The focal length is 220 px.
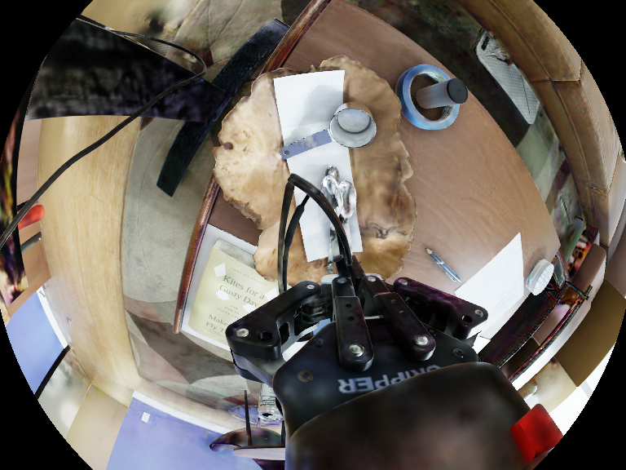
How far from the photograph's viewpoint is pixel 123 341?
1.088 m

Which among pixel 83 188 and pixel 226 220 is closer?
pixel 226 220

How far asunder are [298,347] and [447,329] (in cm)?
41.0

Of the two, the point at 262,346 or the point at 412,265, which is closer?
the point at 262,346

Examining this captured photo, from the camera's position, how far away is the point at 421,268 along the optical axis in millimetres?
368

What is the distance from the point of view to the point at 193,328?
366 millimetres

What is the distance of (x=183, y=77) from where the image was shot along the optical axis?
259 millimetres

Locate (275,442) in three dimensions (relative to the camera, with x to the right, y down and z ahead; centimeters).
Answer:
(-24.9, 139.1, 100.8)

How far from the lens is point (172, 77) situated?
233 mm

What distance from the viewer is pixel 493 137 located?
0.879 feet

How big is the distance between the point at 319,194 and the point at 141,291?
3.861 feet

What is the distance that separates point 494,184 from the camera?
11.94 inches

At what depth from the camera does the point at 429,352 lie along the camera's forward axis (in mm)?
64

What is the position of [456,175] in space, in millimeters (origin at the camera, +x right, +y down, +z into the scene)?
(231, -97, 297)

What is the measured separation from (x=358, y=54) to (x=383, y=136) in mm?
127

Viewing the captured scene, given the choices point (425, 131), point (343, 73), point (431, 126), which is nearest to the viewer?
point (343, 73)

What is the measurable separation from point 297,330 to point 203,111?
1.724ft
